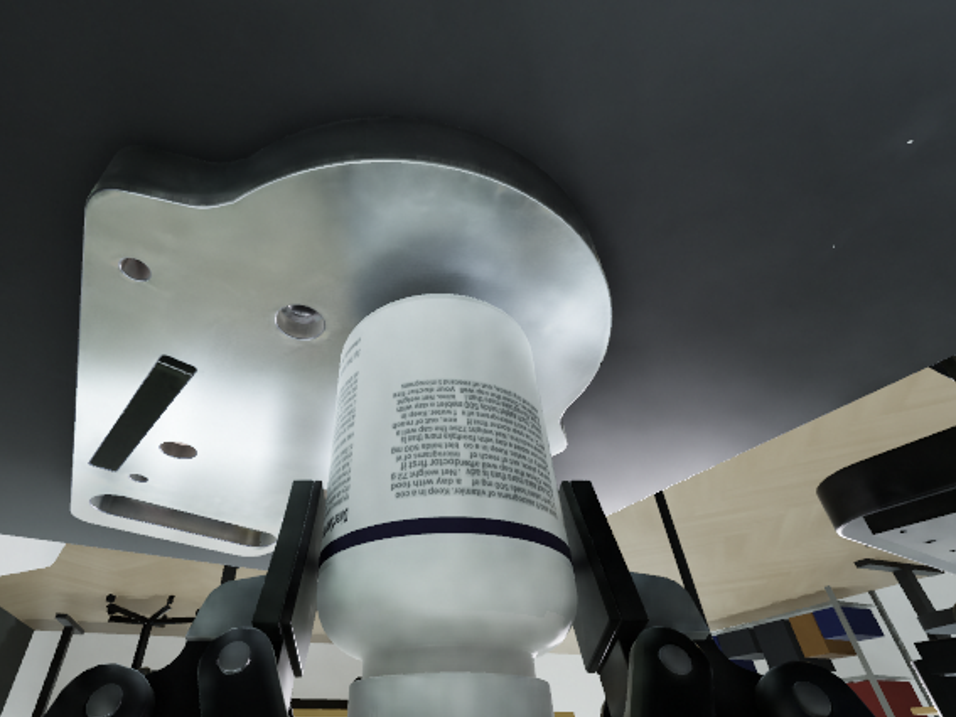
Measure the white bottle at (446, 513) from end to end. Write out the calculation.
Real size ≈ 8.2 cm
Opposite edges: (446, 293), (446, 672)
Apparent size = 672 - 293 = 379 px
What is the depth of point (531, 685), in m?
0.086
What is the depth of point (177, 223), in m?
0.122
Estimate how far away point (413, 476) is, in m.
0.095
